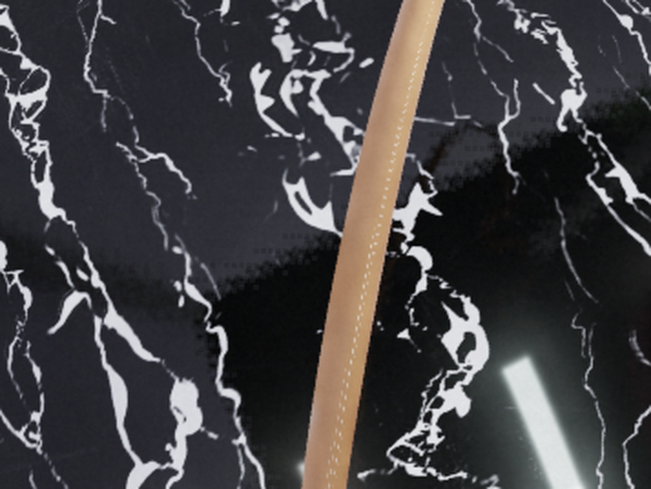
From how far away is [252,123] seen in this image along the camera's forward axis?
21.6cm

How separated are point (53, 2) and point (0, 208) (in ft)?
0.371

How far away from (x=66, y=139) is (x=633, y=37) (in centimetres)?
26.0

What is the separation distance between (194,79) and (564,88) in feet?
0.512

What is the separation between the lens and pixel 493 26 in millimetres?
216

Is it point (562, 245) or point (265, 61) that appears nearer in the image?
point (562, 245)

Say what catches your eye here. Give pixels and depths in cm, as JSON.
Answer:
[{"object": "orange hanger", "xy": [420, 35], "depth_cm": 7.7}]

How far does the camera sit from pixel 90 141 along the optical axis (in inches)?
8.71

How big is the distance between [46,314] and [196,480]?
9.3 centimetres

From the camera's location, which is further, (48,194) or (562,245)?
(48,194)

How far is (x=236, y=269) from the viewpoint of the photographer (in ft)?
0.669

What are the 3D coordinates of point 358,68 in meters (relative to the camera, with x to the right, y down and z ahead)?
(0.014, -0.072, 0.217)

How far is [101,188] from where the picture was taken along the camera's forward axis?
0.709 ft

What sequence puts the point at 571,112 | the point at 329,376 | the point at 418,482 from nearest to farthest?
1. the point at 329,376
2. the point at 418,482
3. the point at 571,112

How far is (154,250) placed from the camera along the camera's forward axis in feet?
0.683

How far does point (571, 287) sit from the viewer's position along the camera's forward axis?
19.2 centimetres

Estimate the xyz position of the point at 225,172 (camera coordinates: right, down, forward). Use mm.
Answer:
(-39, -29, 212)

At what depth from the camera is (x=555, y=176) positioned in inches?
7.91
